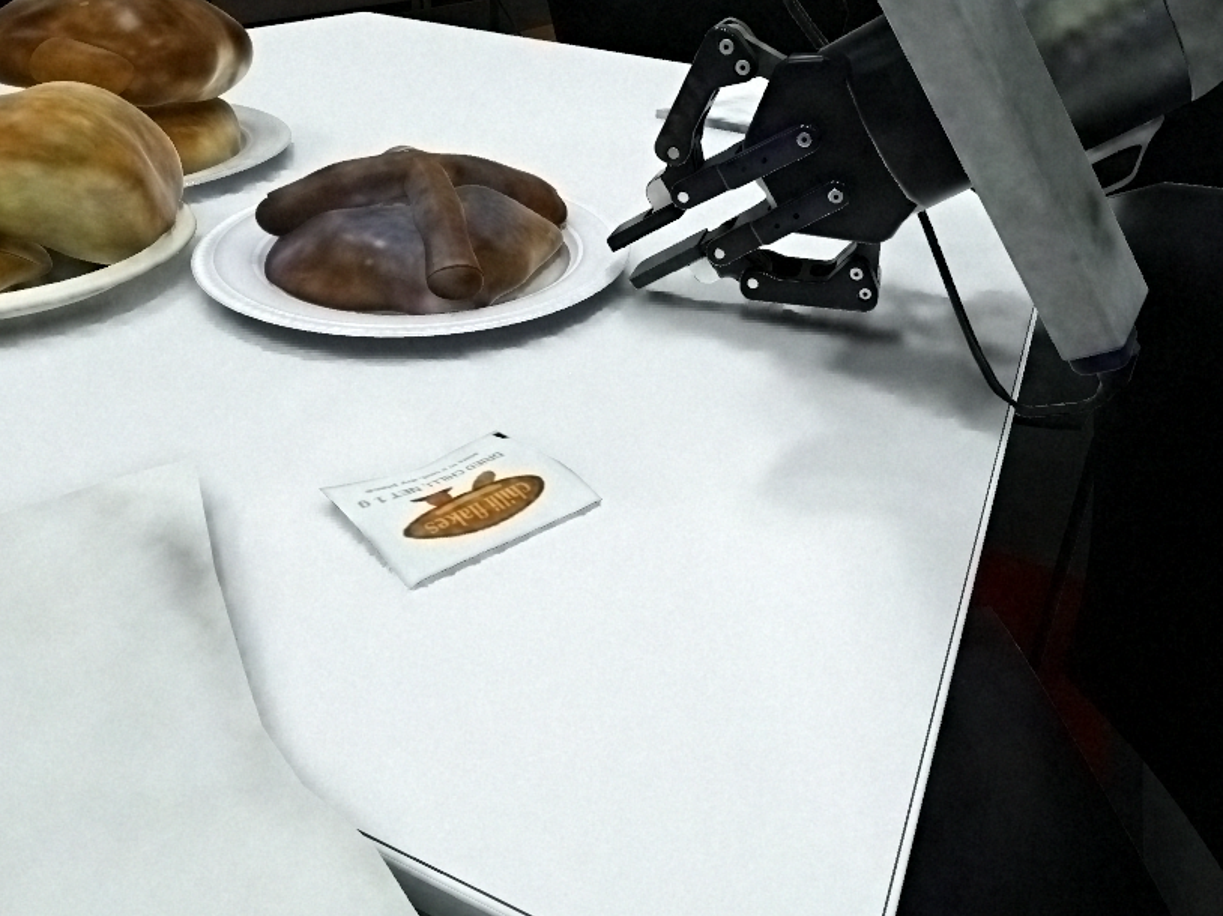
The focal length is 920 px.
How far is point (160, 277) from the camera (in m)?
0.399
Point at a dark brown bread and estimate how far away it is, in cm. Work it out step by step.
Pixel: (355, 225)
Endpoints: (256, 222), (563, 238)
Apparent size = √((563 - 256)² + (238 - 222)²) = 307 px
Real size ≈ 13.0 cm
Distance from the camera = focal length × real size / apparent size = 920 × 13.0 / 307 = 39.0 cm
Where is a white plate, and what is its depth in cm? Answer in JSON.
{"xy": [266, 131], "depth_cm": 55.9}
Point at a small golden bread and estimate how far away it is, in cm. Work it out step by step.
Pixel: (96, 141)
Endpoints: (47, 247), (91, 85)
Apparent size = √((91 - 47)² + (247 - 85)²) = 168 px
Real size ≈ 7.1 cm
Distance from the camera = focal length × real size / apparent size = 920 × 7.1 / 168 = 38.9 cm
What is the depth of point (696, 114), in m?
0.365
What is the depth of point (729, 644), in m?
0.240
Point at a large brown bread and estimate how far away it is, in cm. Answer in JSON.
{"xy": [203, 53], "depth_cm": 48.5}
